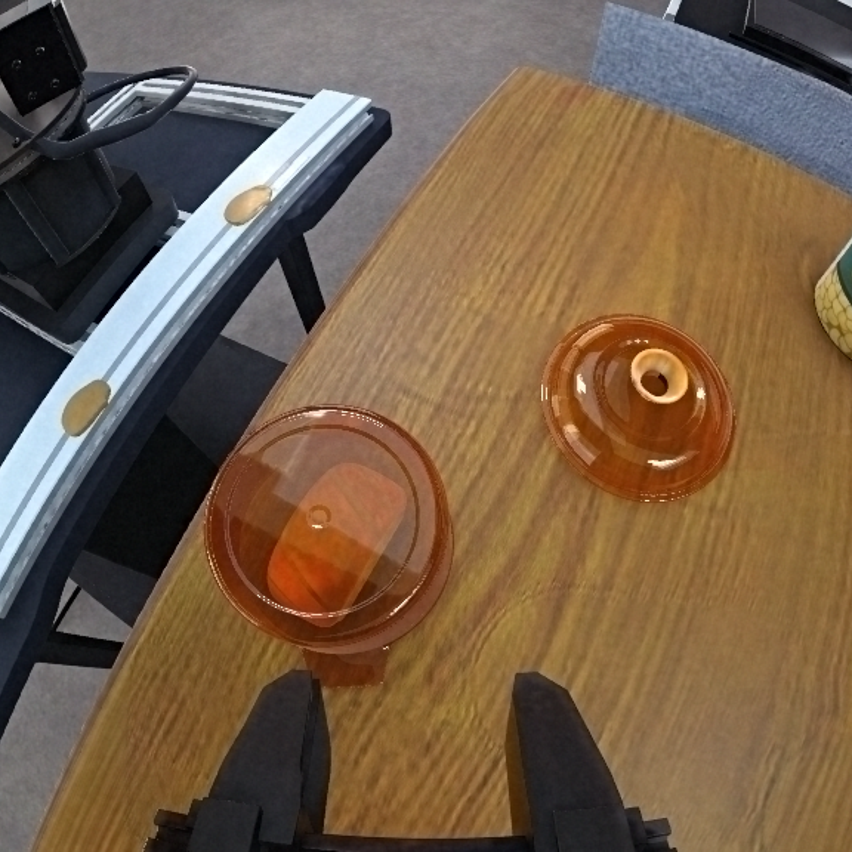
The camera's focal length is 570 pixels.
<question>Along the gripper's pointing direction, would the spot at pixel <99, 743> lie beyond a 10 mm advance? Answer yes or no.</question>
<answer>Yes</answer>
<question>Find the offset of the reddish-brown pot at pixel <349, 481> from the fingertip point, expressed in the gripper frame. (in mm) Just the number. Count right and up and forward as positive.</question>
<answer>(-23, 23, 71)</answer>
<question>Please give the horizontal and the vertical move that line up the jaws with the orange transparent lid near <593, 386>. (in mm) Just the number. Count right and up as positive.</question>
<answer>(66, 39)</answer>
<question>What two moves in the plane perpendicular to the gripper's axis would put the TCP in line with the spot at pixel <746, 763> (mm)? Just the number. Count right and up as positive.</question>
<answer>(123, -76)</answer>
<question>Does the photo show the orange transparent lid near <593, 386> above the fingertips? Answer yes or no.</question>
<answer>Yes</answer>
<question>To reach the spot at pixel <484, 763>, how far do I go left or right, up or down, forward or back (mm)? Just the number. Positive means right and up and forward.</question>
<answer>(21, -69, 29)</answer>
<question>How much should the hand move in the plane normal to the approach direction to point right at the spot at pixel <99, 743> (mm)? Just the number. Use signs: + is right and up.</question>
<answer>(-129, -76)</answer>
